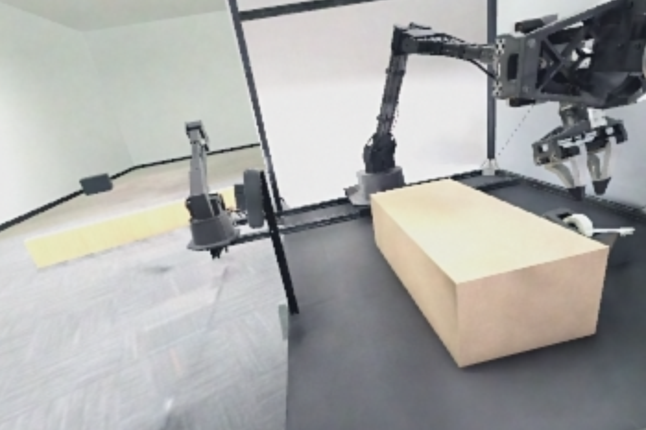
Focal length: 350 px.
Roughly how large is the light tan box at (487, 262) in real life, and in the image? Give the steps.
Real size ≈ 27.0 cm
Edges: (402, 284), (589, 238)
Size in pixels = √((589 − 402)² + (284 − 238)²) = 193 px
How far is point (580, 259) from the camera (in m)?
0.401
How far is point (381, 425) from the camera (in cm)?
38.2
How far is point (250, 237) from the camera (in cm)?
97.0
